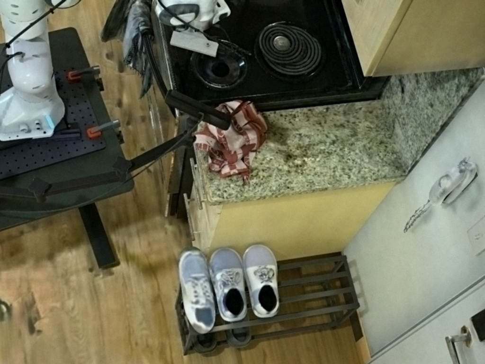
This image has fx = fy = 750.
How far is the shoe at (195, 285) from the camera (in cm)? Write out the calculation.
Actual size ~ 31.1 cm
Opposite edges: (190, 246), (203, 333)
Size in the image = sqrt((203 - 190)**2 + (333 - 246)**2) = 88 px
Distance from the camera = focal length * actual size / size in the image = 750 * 31.1 / 88 = 265.1 cm
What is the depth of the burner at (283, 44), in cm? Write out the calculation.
Actual size ~ 15.1 cm
Opposite edges: (259, 39), (305, 49)
Size in the image = sqrt((305 - 259)**2 + (49 - 39)**2) = 47 px
Distance from the camera = focal length * actual size / size in the image = 750 * 15.1 / 47 = 241.0 cm
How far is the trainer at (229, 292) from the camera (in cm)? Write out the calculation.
Actual size ~ 26.2 cm
Opposite edges: (223, 247), (233, 321)
Size in the image = sqrt((233 - 223)**2 + (321 - 247)**2) = 75 px
Distance from the camera = focal length * actual size / size in the image = 750 * 26.2 / 75 = 262.0 cm
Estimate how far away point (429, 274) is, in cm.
225.3
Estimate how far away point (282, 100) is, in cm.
230.2
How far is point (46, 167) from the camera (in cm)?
224.0
